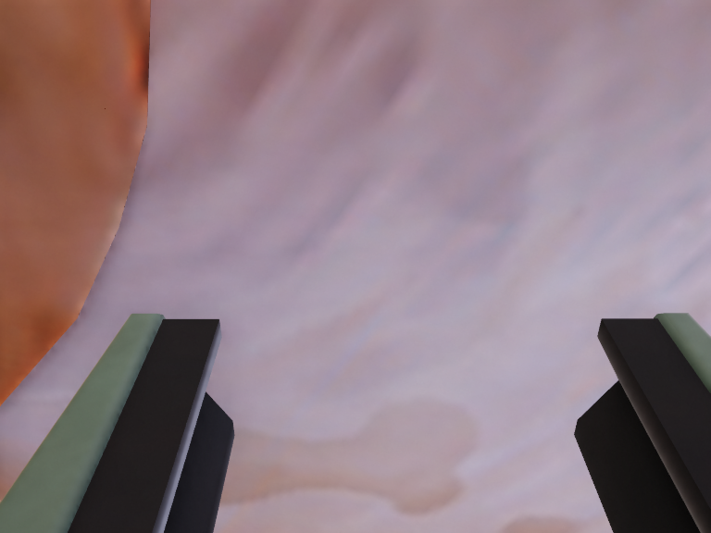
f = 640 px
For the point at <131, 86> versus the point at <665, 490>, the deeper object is the point at <131, 86>.
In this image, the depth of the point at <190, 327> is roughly 3.3 inches.
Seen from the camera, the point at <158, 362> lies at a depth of 3.0 inches.
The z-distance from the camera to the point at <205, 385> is 3.1 inches.
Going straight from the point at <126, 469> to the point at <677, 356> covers 2.5 inches.
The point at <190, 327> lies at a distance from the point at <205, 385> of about 0.4 inches.
